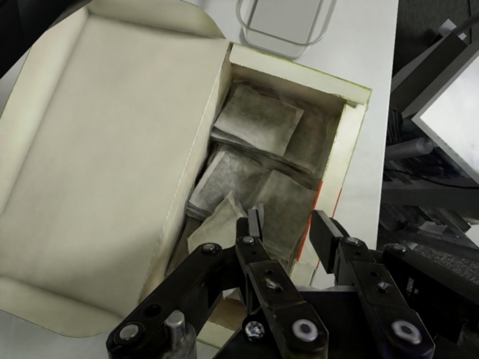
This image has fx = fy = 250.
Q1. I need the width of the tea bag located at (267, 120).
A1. approximately 8 cm

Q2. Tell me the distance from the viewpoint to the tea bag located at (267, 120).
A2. approximately 26 cm

